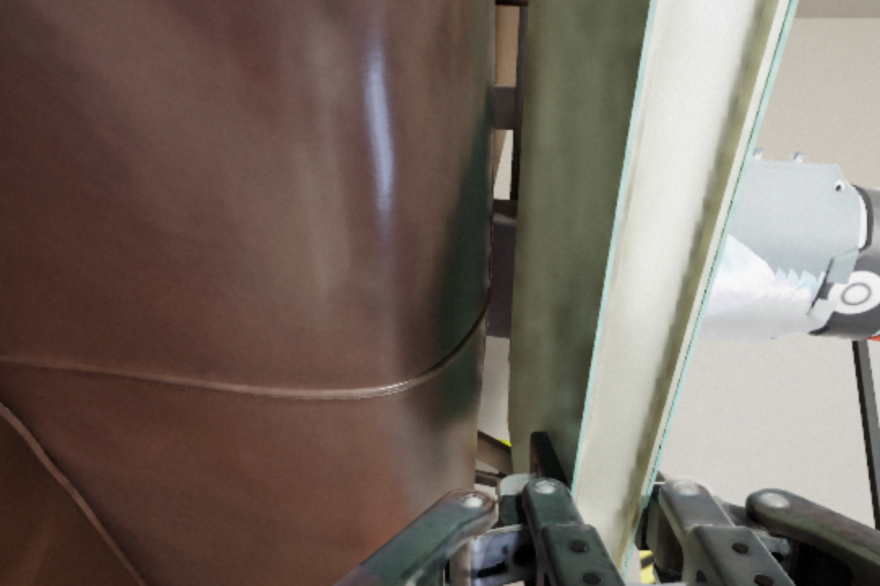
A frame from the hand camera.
Along the tool's pointing axis, how far past the tip is the spot at pixel 418,278? Reply in plain English.
The spot at pixel 418,278 is 1 inch ahead.
Determine if the end effector, advanced 6 inches along its pointing direction, would still be short of the spot at pixel 54,495. Yes or no?
No.
you're the gripper. is the spot at pixel 854,320 less than 20 inches from your fingertips? Yes or no?
Yes.
From the jaws, how far left or right is the spot at pixel 418,278? Reply in plain English.
2 inches left.
